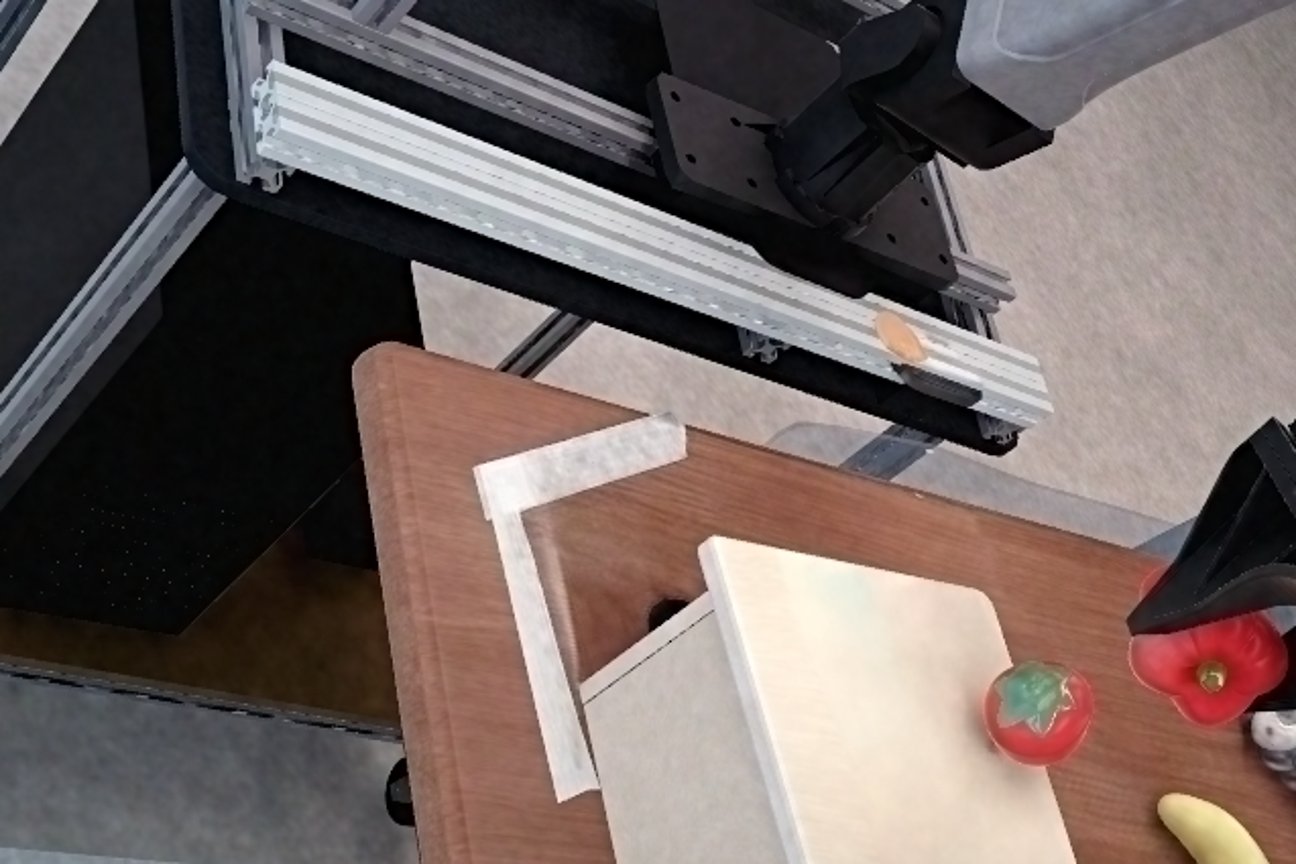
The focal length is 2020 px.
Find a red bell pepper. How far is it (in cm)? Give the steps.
Position in the image: (1219, 669)
Opposite edges: (1145, 686), (1287, 658)
Span in the image = sqrt((1287 - 1145)^2 + (686 - 658)^2) = 145 px
Real span ≈ 4.8 cm
Distance = focal length * real span / span in the image = 2020 * 4.8 / 145 = 66.9 cm
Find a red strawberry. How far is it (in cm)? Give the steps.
Position in the image: (1018, 716)
Opposite edges: (982, 712), (1092, 712)
Span in the image = 1092 - 982 = 110 px
Real span ≈ 4.0 cm
Distance = focal length * real span / span in the image = 2020 * 4.0 / 110 = 73.5 cm
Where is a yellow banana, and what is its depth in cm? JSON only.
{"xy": [1215, 840], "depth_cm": 98.8}
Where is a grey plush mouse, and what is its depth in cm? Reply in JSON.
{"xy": [1282, 734], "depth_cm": 107.8}
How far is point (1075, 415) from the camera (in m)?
2.58
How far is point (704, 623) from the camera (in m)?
0.74
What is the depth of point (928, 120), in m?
0.95
